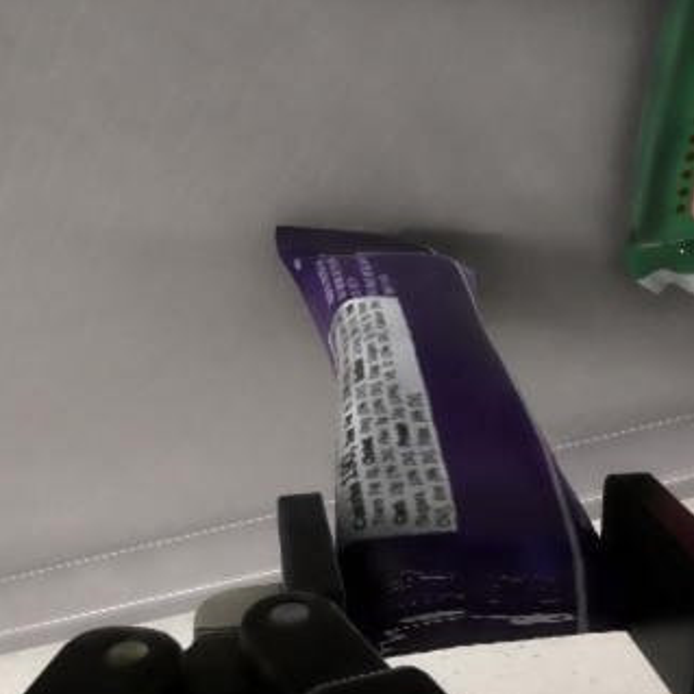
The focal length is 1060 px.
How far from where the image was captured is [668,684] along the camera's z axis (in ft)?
0.474

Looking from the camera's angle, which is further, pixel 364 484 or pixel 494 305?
pixel 494 305

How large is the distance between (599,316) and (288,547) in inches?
6.82

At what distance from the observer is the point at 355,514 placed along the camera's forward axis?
0.165 m

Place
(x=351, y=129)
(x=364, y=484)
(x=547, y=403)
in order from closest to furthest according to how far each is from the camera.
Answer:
(x=364, y=484) → (x=351, y=129) → (x=547, y=403)

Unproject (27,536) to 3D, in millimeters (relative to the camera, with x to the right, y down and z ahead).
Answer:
(-101, 60, 327)

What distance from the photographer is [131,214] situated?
0.258 meters

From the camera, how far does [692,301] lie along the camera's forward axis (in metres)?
0.295

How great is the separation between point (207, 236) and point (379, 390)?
91 mm

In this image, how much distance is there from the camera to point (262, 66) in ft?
0.784

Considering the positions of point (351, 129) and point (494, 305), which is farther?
point (494, 305)

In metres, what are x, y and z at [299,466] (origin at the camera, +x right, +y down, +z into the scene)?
(-0.015, 0.036, 0.320)

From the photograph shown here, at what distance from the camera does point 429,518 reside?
0.538ft

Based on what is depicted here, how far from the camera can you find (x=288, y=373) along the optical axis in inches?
11.65

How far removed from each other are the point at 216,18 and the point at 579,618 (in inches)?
5.75

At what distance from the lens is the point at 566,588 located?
6.24 inches

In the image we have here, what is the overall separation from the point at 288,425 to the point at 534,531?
0.153 m
